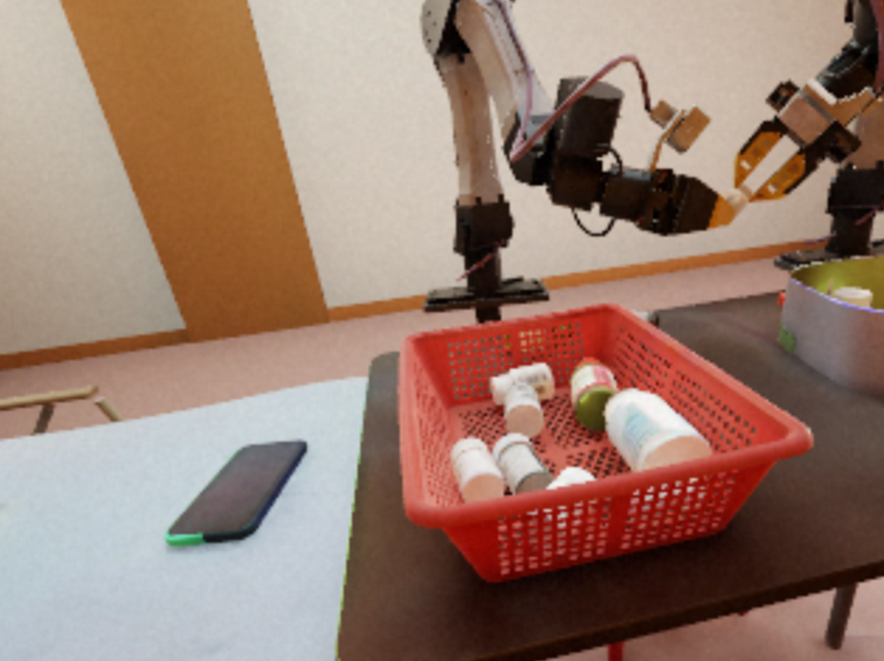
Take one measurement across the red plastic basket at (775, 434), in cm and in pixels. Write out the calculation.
Actual size ~ 22.6 cm
Opposite edges: (402, 465), (776, 407)
Size in the image = sqrt((776 - 402)**2 + (465 - 407)**2) = 378 px
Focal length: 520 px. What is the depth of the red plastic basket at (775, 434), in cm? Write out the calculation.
Distance from the camera = focal length * actual size / size in the image = 520 * 22.6 / 378 = 31.1 cm
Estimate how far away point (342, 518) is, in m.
0.43
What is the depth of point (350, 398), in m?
0.65
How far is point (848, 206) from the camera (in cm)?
83.7
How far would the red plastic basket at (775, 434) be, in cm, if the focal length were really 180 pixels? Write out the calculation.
Distance from the camera = focal length * actual size / size in the image = 180 * 22.6 / 378 = 10.8 cm
